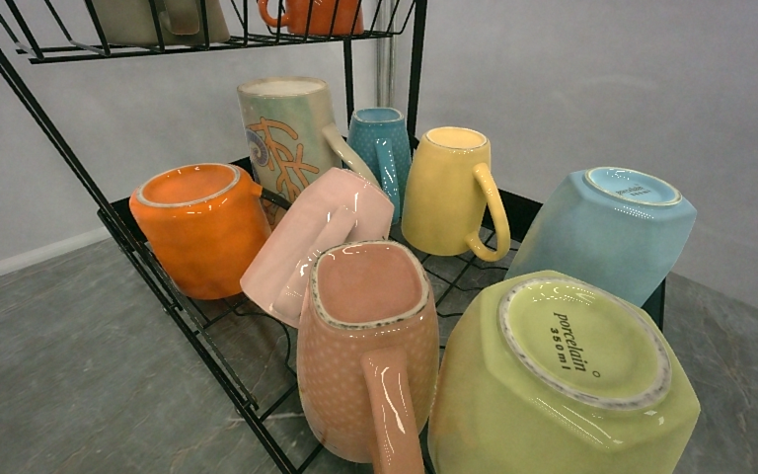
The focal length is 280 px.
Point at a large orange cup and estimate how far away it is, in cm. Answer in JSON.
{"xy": [193, 215], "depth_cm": 19.0}
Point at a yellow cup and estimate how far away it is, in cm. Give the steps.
Position in the image: (449, 219)
Endpoints: (453, 255), (468, 129)
Span in the image = sqrt((468 - 453)**2 + (255 - 129)**2) = 127 px
Actual span ~ 11.8 cm
Depth = focal length * actual span / span in the image = 280 * 11.8 / 127 = 26.0 cm
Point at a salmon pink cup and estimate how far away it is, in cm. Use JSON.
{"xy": [348, 406], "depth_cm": 11.9}
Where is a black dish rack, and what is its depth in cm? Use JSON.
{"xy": [128, 226], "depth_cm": 28.1}
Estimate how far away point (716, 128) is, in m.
0.274
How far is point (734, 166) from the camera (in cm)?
27.5
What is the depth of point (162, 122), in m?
0.357
